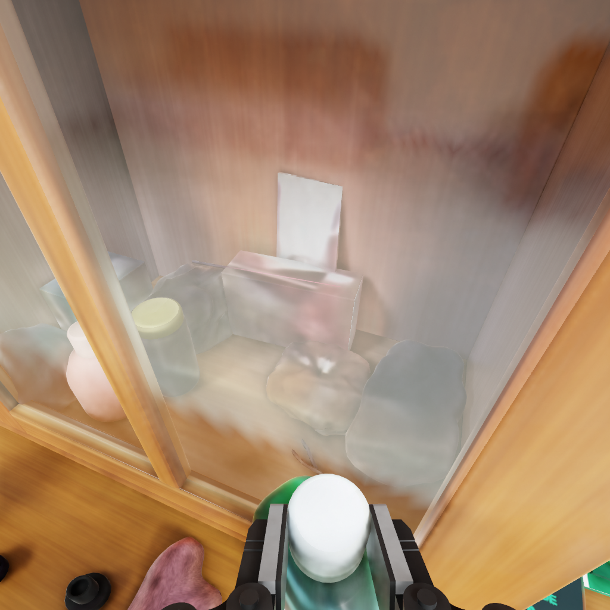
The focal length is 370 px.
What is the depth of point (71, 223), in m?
0.163
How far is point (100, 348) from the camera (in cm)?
21.2
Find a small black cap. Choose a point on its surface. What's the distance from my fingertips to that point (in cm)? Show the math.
Where the fingertips would meet: pixel (328, 537), depth ~ 13.7 cm
Small black cap: pixel (89, 596), depth ~ 30.6 cm
Ahead = object depth - fingertip depth = 30.6 - 13.7 = 16.9 cm
Right of the fingertips ~ -18.7 cm
Down from the fingertips ~ 15.5 cm
Straight-line distance = sqrt(ahead**2 + right**2 + down**2) = sqrt(16.9**2 + (-18.7)**2 + 15.5**2) = 29.6 cm
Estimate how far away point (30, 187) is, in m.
0.149
